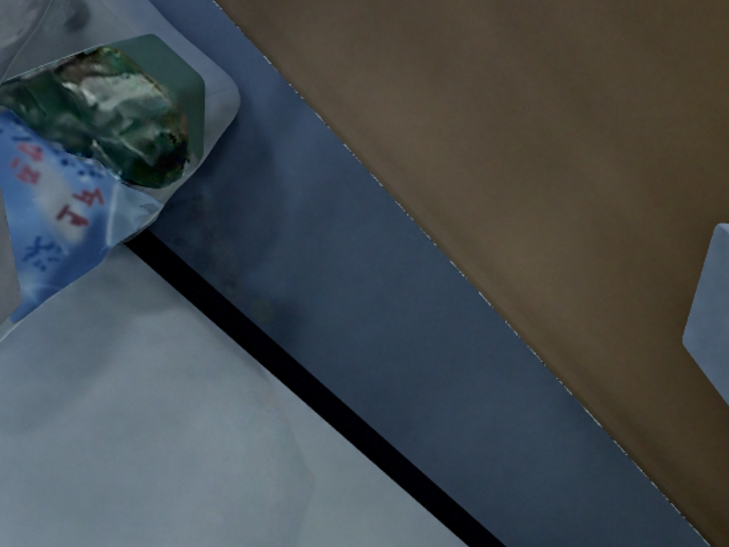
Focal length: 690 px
Q: What's the depth of pixel (439, 294) in this frame?
Options: 0.8 m | 2.0 m | 1.3 m | 0.5 m
A: 1.3 m
Q: How far does the camera sit from pixel (467, 129)?
Options: 0.2 m | 0.3 m
A: 0.2 m
Q: Which sits closer to the camera, pixel (629, 463) or pixel (593, 393), in this frame?
Options: pixel (593, 393) | pixel (629, 463)
A: pixel (593, 393)
Q: checking depth order, pixel (601, 406) or pixel (454, 533) nearer the camera?
Options: pixel (601, 406) | pixel (454, 533)
A: pixel (601, 406)
Q: What's the camera depth reading for pixel (448, 346)?
Options: 2.5 m | 1.3 m
A: 1.3 m
Q: How far is pixel (593, 393) from pixel (629, 463)?
Options: 2.7 m | 1.3 m
A: 1.3 m
